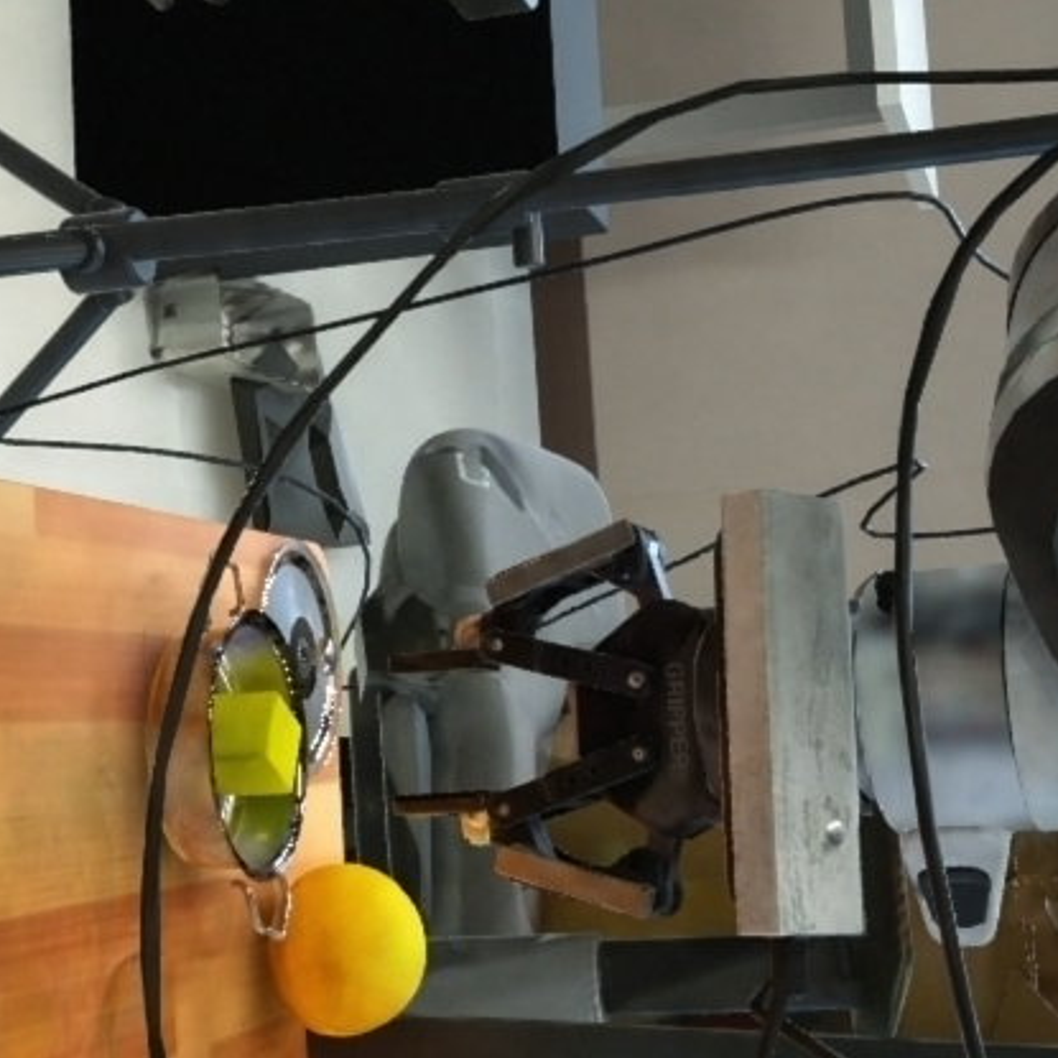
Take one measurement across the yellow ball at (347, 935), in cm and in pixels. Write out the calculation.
Actual size: about 6.6 cm
Edge pixels: (347, 864), (347, 1035)
Size in the image = 1035 - 864 = 171 px
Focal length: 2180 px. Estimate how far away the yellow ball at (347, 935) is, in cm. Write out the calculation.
Depth = focal length * actual size / size in the image = 2180 * 6.6 / 171 = 84.1 cm
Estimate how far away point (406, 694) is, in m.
1.47
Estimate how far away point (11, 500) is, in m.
0.69
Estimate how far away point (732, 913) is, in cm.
144.5
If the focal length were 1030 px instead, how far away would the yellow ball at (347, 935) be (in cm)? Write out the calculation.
Depth = focal length * actual size / size in the image = 1030 * 6.6 / 171 = 39.8 cm
